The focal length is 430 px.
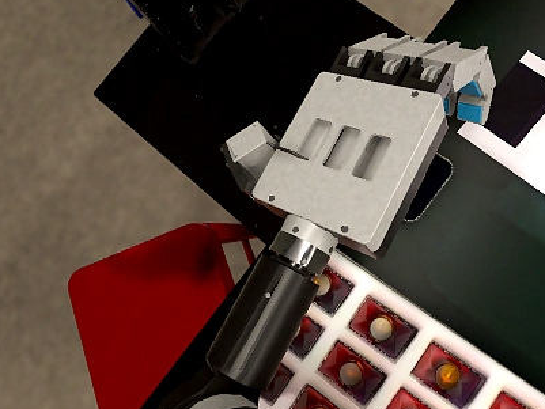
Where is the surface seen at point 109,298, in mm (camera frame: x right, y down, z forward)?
(-303, 175, 823)

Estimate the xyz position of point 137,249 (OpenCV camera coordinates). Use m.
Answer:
(-0.251, 0.084, 0.825)

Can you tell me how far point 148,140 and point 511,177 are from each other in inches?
29.70

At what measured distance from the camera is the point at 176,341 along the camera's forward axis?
0.78 metres

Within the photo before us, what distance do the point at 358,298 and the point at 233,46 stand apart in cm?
70.7

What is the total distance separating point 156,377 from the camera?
2.554ft

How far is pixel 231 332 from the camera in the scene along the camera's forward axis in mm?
277

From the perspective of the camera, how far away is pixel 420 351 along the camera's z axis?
375 mm

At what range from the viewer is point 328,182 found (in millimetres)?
292

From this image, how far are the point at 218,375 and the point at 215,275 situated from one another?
0.51m

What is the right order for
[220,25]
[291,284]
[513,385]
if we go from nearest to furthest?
[291,284] < [513,385] < [220,25]

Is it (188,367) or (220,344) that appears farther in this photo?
(188,367)

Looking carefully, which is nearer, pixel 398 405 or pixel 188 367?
pixel 398 405

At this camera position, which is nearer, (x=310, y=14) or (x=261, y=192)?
(x=261, y=192)

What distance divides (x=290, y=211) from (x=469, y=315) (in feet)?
0.79

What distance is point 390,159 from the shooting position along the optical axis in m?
0.28

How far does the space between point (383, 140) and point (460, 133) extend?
191mm

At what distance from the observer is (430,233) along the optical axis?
43.3 cm

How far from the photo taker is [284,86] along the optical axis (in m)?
0.91

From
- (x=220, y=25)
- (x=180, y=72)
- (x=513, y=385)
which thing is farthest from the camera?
(x=180, y=72)

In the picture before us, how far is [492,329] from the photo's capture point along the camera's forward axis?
40.5 cm

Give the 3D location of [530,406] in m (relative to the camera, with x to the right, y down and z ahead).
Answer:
(0.218, 0.171, 0.348)

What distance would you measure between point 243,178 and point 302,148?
0.160ft
